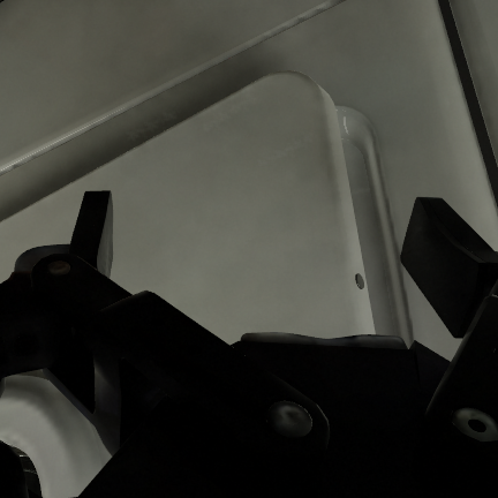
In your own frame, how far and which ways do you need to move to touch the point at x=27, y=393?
95 mm to the left, 130 mm down and 55 mm forward
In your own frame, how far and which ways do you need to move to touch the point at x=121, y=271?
46 mm to the left, 74 mm down and 78 mm forward
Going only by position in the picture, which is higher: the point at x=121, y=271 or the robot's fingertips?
The robot's fingertips
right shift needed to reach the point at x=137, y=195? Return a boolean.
False
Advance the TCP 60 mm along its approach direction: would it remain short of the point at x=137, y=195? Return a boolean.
True
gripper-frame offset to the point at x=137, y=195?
38 mm to the left, 45 mm down and 103 mm forward
